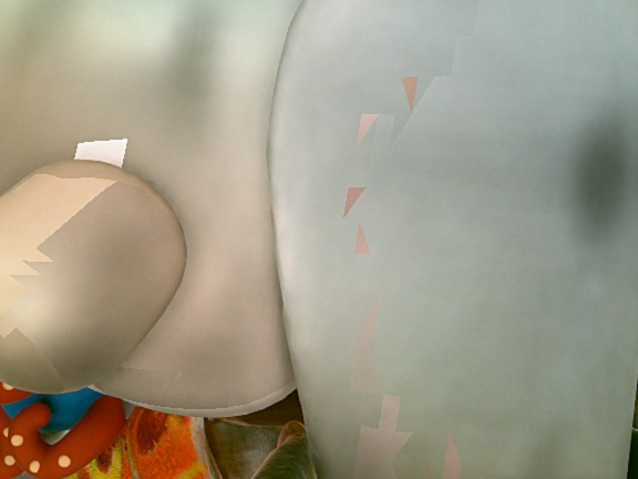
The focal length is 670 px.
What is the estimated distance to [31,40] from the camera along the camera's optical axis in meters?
0.141

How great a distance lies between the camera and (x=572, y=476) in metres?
0.123

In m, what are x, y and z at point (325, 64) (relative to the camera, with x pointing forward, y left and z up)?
(0.137, -0.001, 0.036)

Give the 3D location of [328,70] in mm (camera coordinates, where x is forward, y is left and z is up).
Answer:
(137, -2, 35)

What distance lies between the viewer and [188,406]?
5.22 inches

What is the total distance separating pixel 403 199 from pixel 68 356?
0.221ft

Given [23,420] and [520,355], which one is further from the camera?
[23,420]

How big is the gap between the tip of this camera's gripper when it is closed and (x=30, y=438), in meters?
0.186

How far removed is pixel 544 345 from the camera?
0.125 meters

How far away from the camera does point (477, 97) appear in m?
0.134

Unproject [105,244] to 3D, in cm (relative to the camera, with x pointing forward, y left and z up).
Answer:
(11.7, 3.8, -0.1)

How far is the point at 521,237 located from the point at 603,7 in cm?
5.5

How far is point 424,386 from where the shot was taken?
0.123 m

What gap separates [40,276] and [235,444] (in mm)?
242

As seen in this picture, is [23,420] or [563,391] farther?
[23,420]

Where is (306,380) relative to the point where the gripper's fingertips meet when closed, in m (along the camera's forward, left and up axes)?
(-0.023, 0.034, 0.023)

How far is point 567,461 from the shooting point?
4.83 inches

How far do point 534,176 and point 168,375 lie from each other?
8.2 centimetres

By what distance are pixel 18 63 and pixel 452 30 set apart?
9.1 cm

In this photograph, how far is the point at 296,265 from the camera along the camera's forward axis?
5.10 inches

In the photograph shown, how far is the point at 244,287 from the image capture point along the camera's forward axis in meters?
0.134

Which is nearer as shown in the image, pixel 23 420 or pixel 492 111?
pixel 492 111

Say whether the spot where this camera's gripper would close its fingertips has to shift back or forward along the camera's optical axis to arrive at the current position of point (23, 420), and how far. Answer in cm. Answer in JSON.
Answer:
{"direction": "forward", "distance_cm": 11.0}

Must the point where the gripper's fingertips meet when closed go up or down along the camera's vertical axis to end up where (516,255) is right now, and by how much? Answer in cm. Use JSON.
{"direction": "up", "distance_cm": 4.6}

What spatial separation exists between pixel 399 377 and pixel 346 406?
1.1 centimetres
